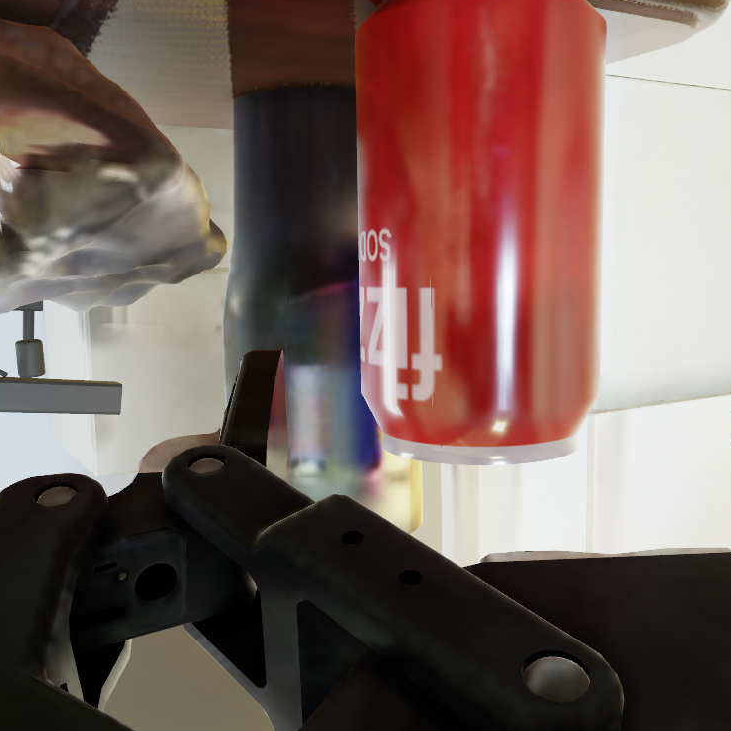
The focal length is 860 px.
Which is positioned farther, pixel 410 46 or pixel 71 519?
pixel 410 46

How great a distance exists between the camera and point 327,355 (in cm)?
33.8

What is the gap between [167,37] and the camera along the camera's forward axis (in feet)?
0.85

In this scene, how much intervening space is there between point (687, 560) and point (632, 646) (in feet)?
0.06

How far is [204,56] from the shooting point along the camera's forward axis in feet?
0.93

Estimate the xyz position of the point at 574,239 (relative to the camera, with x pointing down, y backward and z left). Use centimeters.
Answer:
(-3.2, -21.4, -5.2)

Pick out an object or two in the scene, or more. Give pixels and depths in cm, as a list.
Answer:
- red soda can (517, 79): 20.3 cm

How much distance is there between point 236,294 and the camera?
35.4cm

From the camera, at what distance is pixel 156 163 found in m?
0.20

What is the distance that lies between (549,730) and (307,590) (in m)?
0.03

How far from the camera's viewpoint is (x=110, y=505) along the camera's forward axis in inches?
4.57

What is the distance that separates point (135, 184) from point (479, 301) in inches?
3.34

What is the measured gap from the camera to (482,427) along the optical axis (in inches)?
8.49

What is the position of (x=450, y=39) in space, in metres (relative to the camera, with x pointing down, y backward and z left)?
(-0.077, -0.203, -0.020)

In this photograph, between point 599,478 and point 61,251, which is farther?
point 599,478

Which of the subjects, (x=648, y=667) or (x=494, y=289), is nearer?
(x=648, y=667)

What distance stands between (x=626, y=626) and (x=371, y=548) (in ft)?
0.09

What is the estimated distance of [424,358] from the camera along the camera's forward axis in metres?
0.22
